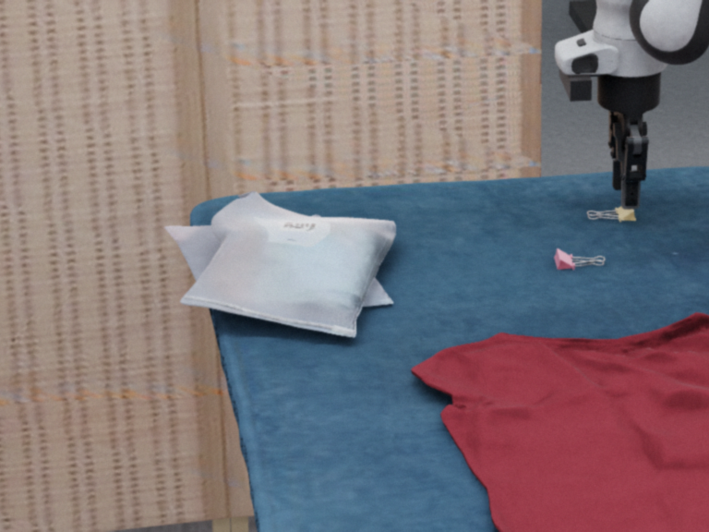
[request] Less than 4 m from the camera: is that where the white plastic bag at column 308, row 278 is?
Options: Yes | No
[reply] Yes
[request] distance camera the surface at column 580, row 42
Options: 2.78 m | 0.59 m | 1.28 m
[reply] 2.78 m
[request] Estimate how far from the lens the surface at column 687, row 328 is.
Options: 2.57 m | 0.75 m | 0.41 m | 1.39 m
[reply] 2.57 m
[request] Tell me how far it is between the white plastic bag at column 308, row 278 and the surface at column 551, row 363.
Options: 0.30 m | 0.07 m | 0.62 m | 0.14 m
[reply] 0.30 m
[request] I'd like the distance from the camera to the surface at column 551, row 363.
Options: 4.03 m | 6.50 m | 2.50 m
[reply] 2.50 m
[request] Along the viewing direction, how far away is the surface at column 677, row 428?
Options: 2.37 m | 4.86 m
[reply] 2.37 m
